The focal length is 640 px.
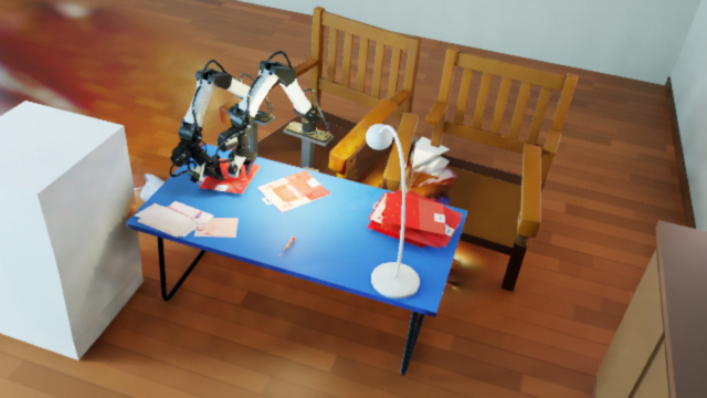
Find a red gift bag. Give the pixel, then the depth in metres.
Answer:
[435,220], 2.430 metres

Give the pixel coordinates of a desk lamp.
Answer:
[397, 281]

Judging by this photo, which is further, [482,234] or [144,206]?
[482,234]

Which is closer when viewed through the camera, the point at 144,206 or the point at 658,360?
the point at 658,360

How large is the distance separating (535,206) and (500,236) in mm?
326

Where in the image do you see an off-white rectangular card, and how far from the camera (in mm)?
(172,220), 2407 mm

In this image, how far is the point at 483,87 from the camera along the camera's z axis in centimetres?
311.7

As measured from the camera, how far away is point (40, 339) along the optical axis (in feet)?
8.123

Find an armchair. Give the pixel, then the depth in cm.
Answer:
[503, 219], 297.0 cm

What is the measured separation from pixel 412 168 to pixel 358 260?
996 mm

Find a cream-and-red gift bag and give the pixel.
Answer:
(296, 190)

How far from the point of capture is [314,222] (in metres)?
2.469

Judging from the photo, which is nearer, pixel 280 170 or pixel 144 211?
pixel 144 211

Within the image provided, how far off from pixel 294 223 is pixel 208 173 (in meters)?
0.427

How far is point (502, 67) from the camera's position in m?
3.021

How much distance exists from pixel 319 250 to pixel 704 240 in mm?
1273

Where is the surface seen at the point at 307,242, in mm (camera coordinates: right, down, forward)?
(-170, 162, 2374)

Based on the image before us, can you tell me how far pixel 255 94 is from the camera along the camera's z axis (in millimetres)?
2438

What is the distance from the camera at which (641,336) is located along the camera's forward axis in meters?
1.995

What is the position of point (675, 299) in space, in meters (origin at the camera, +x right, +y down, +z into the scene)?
(0.904, 0.281, 1.800)

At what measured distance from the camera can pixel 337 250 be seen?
2352mm

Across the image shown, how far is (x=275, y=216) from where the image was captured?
2.484m
